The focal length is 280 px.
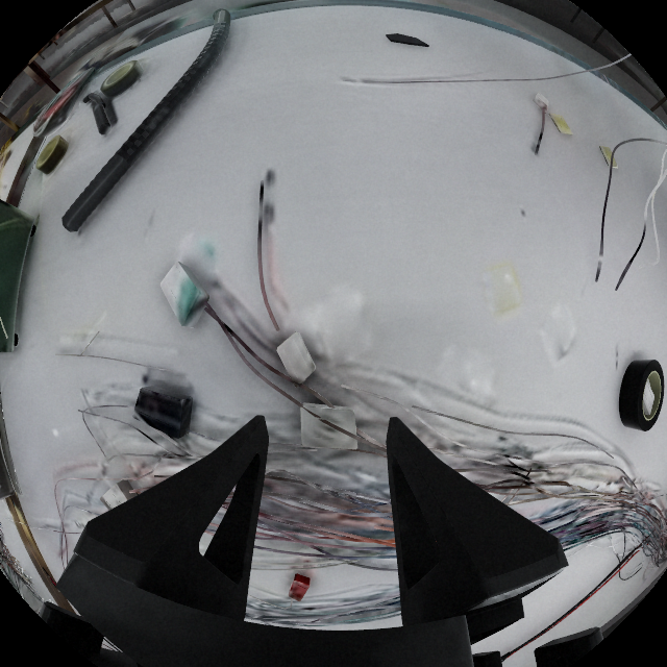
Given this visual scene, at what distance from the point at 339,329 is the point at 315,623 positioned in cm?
20.7

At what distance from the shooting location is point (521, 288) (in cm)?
14.2

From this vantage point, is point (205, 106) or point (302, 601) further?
point (205, 106)

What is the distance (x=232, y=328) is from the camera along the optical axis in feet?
0.469

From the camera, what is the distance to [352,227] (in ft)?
0.479

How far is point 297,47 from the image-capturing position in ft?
0.528

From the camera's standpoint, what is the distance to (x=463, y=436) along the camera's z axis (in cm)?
13.7

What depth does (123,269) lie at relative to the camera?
5.80 inches

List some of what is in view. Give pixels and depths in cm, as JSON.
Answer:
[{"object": "black connector", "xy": [147, 410], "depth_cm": 12.8}, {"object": "loose white connector", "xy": [337, 416], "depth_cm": 13.0}, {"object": "black tape roll", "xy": [633, 380], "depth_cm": 12.3}, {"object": "dark grey tube", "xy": [107, 171], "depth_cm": 13.5}]

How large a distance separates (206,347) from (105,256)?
0.111 m

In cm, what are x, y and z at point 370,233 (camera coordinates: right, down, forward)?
(2.0, -5.4, 14.5)

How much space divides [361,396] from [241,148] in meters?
0.172

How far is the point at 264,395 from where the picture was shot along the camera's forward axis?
0.140m

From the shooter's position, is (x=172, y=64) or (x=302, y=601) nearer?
(x=302, y=601)

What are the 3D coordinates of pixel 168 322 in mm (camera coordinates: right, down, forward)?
(-96, -6, 144)

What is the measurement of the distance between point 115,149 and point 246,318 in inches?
8.39

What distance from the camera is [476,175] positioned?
0.148m

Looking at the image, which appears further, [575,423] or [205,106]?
[205,106]
